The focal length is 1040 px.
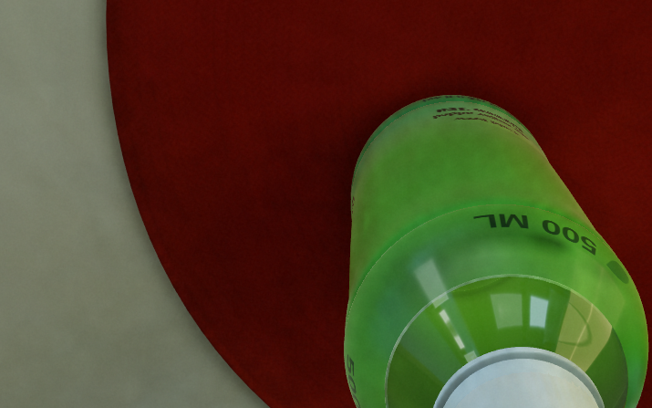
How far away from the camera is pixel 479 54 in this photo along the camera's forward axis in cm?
35.6

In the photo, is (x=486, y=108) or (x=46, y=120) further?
(x=46, y=120)

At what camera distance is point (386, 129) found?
33.5cm

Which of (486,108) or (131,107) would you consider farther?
(131,107)

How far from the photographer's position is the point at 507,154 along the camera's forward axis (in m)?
0.265

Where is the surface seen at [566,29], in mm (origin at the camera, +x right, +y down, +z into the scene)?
(81, -59, 352)

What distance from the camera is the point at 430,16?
353 millimetres

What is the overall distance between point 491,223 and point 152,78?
18.5 cm

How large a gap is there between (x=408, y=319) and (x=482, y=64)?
173mm

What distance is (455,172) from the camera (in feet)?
0.818

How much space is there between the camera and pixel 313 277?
1.243 feet

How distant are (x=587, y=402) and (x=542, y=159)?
0.127m

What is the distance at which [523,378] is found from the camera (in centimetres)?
17.5

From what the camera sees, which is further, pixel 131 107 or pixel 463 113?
pixel 131 107

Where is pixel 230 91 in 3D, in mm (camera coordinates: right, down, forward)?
(-33, -38, 363)

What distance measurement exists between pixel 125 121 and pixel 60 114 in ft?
0.077

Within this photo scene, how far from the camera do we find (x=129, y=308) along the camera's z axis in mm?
389
